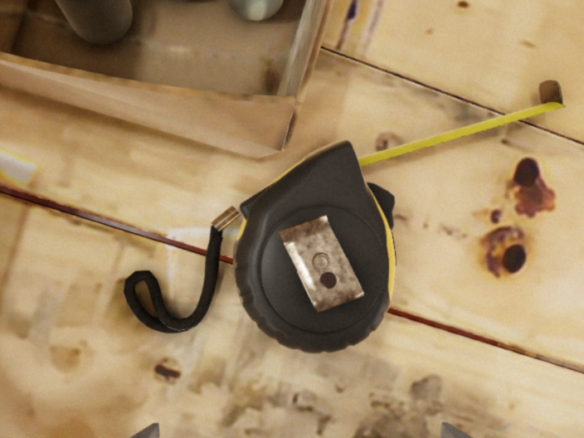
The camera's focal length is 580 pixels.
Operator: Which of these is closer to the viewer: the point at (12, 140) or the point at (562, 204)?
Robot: The point at (12, 140)
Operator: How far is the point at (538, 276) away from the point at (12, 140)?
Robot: 25.9 cm
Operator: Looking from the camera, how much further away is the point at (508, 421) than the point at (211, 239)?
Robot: 4.1 cm
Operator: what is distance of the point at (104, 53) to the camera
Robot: 26.0 cm
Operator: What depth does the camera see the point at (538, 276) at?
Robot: 29.1 cm
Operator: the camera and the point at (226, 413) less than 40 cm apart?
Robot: Yes
